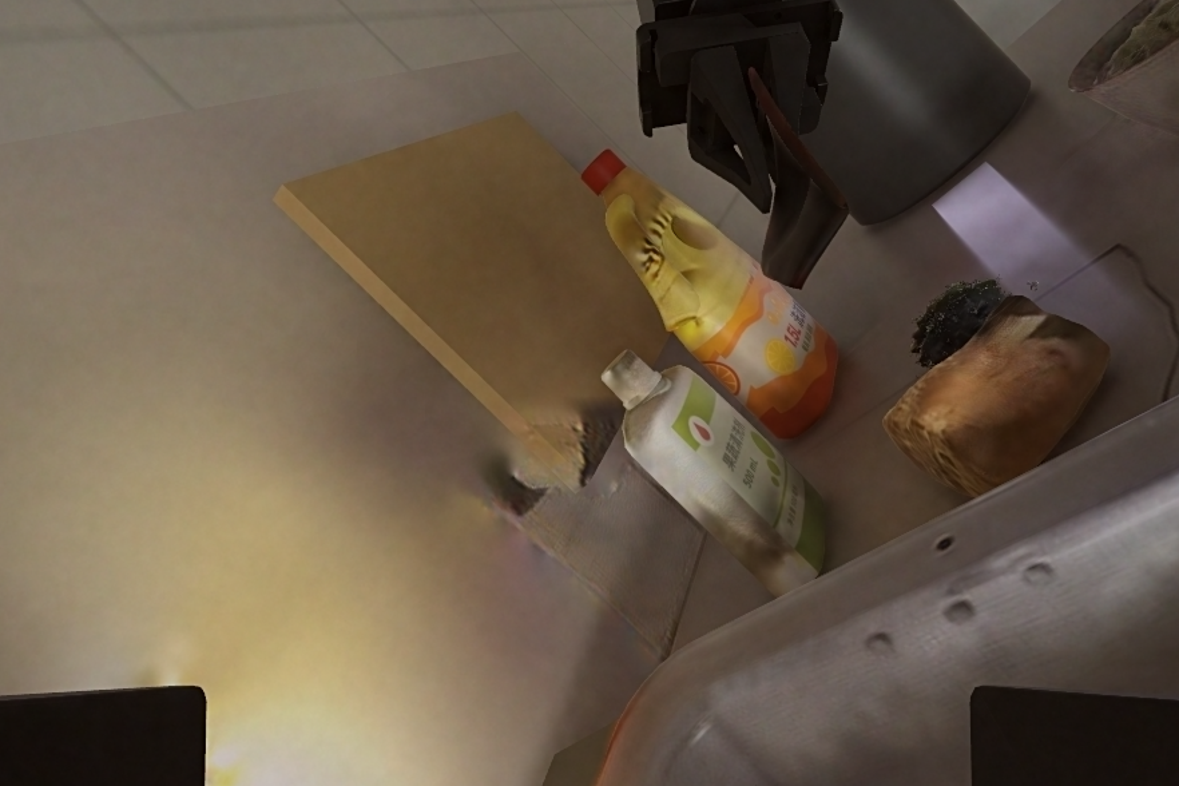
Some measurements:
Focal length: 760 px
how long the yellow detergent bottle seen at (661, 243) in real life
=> approximately 26.4 cm
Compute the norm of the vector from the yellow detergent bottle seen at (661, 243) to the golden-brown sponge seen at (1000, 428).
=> approximately 34.2 cm
